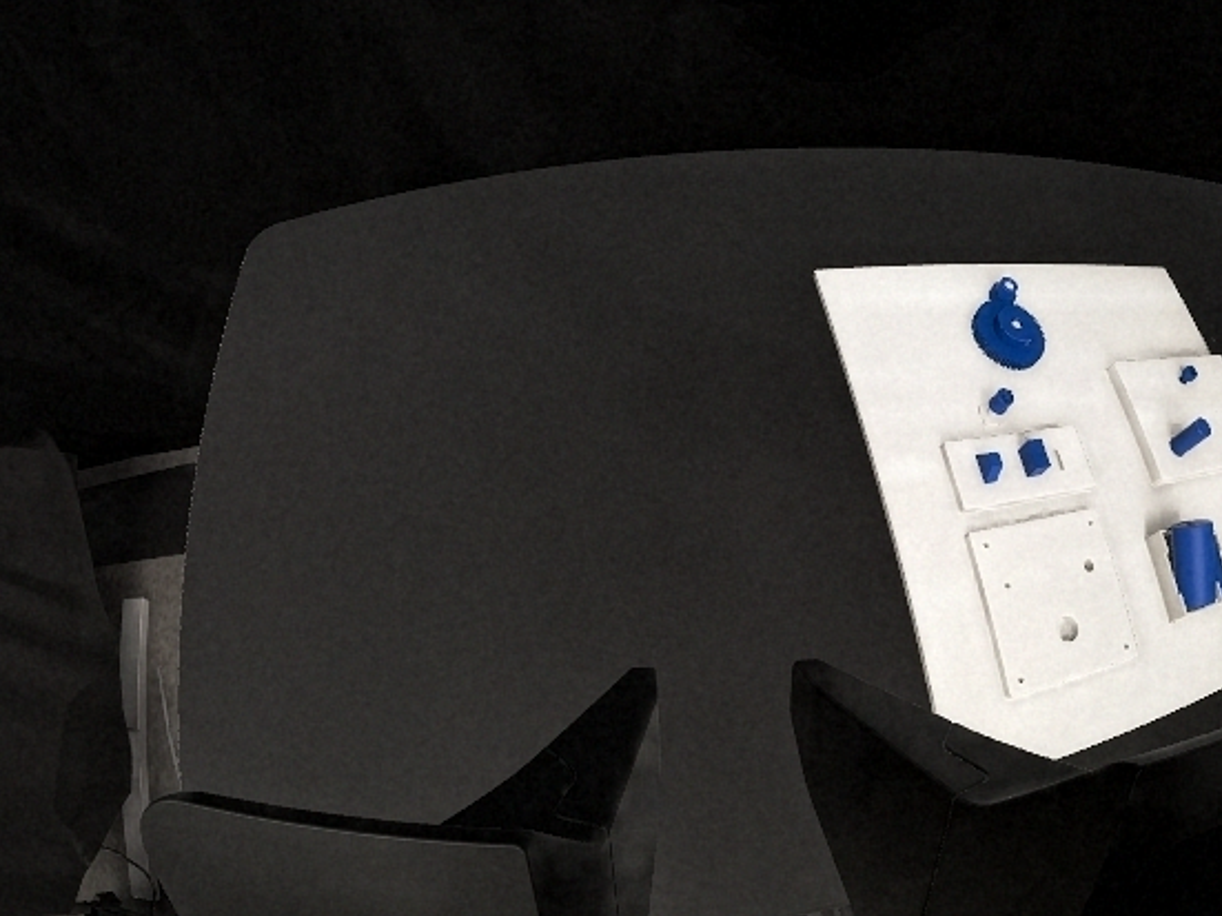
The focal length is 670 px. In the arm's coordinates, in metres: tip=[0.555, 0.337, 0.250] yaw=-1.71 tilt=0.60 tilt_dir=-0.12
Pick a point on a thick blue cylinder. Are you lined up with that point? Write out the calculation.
Thick blue cylinder: at (1189, 582)
Spot straight below the gripper: (682, 733)
Offset right in the picture ≈ 0.355 m
Offset up in the picture ≈ 0.055 m
Picture right, in the arm's axes = (cos(yaw), sin(yaw)) = (cos(-1.71), sin(-1.71)) = (-0.139, -0.990)
Picture up, in the arm's axes = (-sin(yaw), cos(yaw)) = (0.990, -0.139)
Move = offset right × picture right + offset up × picture up = 0.355 × (-0.139, -0.990) + 0.055 × (0.990, -0.139) = (0.005, -0.359) m
Goal = tip + move = (0.555, 0.337) + (0.005, -0.359) = (0.560, -0.022) m
Distance to move = √(0.005² + (-0.359)²) = 0.359 m
Lined up (within 0.02 m)? 0.359 ≥ 0.02, so no
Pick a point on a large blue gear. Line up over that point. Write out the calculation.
Large blue gear: at (1005, 349)
Spot straight below the gripper: (682, 733)
Offset right in the picture ≈ 0.255 m
Offset up in the picture ≈ 0.252 m
Picture right, in the arm's axes = (cos(yaw), sin(yaw)) = (cos(-1.71), sin(-1.71)) = (-0.139, -0.990)
Picture up, in the arm's axes = (-sin(yaw), cos(yaw)) = (0.990, -0.139)
Move = offset right × picture right + offset up × picture up = 0.255 × (-0.139, -0.990) + 0.252 × (0.990, -0.139) = (0.214, -0.287) m
Goal = tip + move = (0.555, 0.337) + (0.214, -0.287) = (0.769, 0.050) m
Distance to move = √(0.214² + (-0.287)²) = 0.358 m
Lined up already (within 0.02 m)? 0.358 ≥ 0.02, so no
